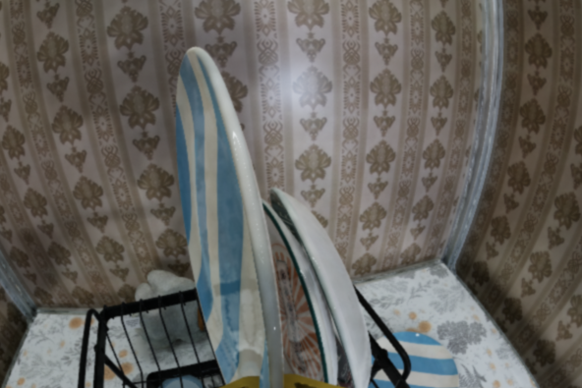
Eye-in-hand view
The distance from the fingertips to the black dish rack located at (99, 376) is 226 mm.
